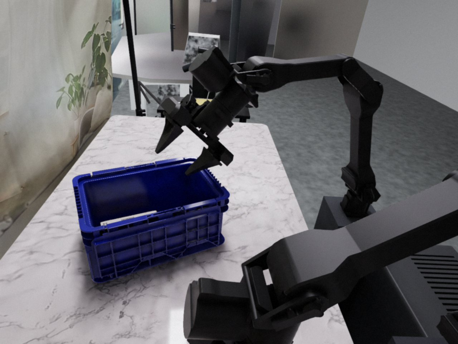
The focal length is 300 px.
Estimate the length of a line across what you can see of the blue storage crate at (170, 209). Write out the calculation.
Real size ~ 29.0 cm
Endpoints: (80, 231), (229, 195)
Apparent size = sqrt((229 - 80)**2 + (231 - 195)**2) = 153 px
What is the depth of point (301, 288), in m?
0.279
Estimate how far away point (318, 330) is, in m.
0.560
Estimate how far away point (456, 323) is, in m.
0.440
